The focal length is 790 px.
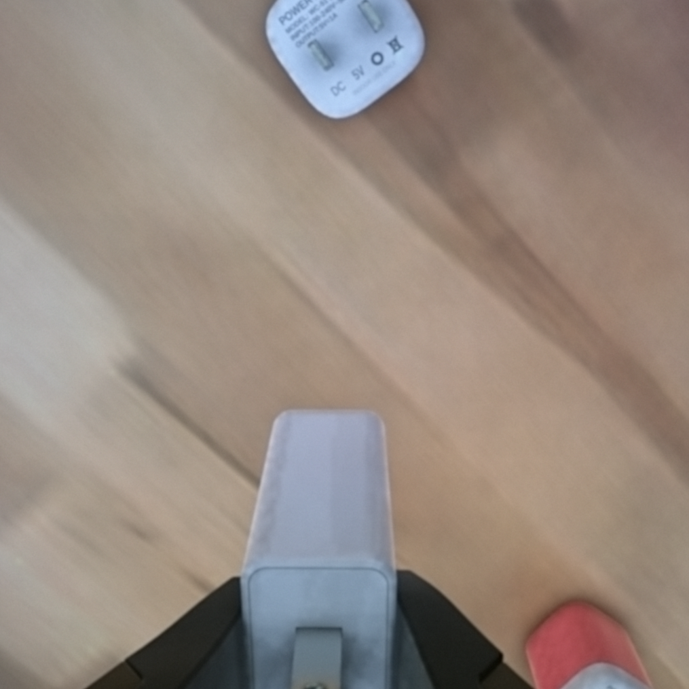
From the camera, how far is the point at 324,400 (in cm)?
23.7

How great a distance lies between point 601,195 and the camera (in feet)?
0.706

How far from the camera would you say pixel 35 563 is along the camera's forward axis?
259mm

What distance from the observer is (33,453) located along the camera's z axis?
0.244 m

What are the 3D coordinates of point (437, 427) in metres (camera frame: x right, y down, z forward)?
(0.028, 0.025, 0.241)

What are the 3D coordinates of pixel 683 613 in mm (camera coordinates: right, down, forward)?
(113, 90, 265)

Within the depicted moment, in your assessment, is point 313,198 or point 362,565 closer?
point 362,565

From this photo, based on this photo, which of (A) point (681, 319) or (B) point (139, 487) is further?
(B) point (139, 487)

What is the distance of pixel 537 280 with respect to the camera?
8.81 inches

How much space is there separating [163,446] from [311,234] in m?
0.081

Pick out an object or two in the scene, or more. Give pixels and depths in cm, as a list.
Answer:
- white adapter (328, 575): 10.9 cm

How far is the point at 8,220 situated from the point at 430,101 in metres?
0.119

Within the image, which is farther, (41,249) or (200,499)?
(200,499)

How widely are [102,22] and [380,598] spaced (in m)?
0.161

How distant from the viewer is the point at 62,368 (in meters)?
0.234

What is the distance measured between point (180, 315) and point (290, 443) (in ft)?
0.323

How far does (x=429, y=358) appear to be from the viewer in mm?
232

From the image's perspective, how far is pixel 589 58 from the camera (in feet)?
0.665
